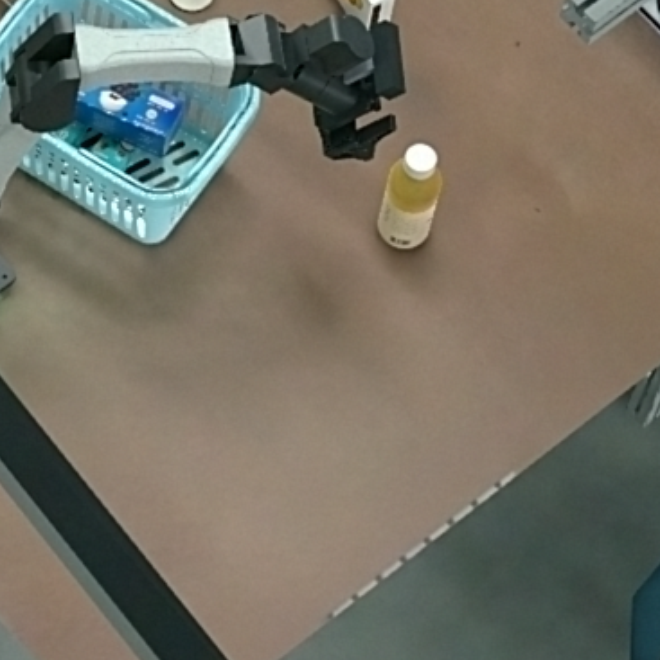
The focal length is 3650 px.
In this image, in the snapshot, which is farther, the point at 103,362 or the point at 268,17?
the point at 103,362

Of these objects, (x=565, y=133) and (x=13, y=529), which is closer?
(x=13, y=529)

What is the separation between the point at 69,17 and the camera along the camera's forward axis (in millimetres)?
4176

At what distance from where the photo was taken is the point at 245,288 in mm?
4567

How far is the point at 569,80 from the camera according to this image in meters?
4.756

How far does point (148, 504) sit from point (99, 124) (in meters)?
0.503

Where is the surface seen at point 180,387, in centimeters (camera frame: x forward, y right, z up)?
(449.5, -18.4, -7.1)

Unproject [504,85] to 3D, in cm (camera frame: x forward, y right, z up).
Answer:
(474.1, 22.6, 31.7)

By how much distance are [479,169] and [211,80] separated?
1.884 feet

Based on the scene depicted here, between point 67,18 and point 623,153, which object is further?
point 623,153

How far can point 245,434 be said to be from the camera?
447.6cm

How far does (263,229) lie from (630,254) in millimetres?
469

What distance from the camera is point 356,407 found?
4509 millimetres

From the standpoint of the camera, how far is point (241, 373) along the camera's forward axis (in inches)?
177.69

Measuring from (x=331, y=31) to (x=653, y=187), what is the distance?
66.0cm

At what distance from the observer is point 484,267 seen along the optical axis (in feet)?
15.148

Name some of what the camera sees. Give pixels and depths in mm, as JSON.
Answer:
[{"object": "light blue plastic basket", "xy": [133, 223], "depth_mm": 4538}]

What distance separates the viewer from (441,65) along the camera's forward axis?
4.745 metres
